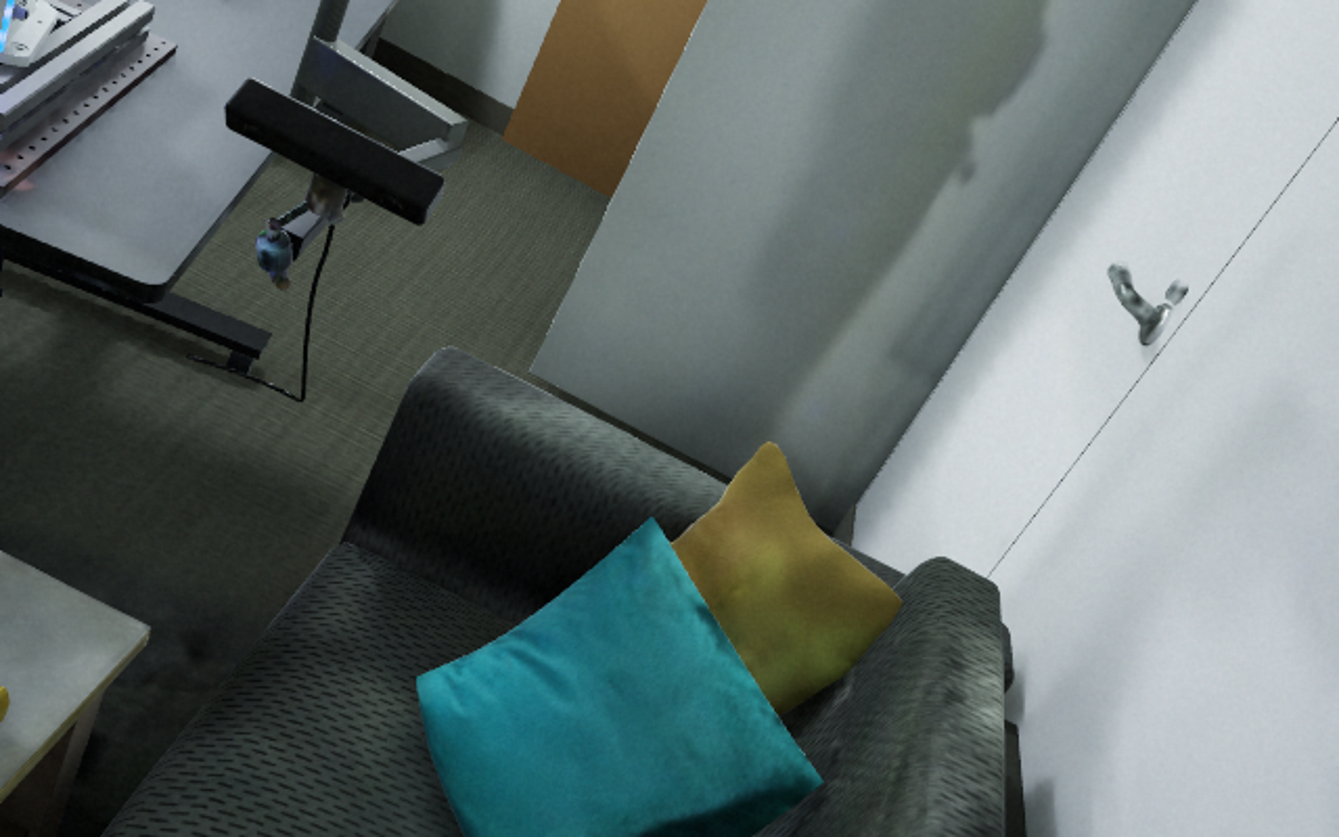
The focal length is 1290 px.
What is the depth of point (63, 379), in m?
2.15
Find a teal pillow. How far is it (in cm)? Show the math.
Location: (643, 668)
Opposite edges: (462, 831), (738, 653)
Size in the image = √((738 − 462)² + (831 − 653)²) = 328 px
True size ≈ 29.9 cm
Depth = focal length × true size ÷ size in the image = 1290 × 29.9 ÷ 328 = 117.6 cm
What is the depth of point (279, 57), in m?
1.68
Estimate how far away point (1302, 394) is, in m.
1.24
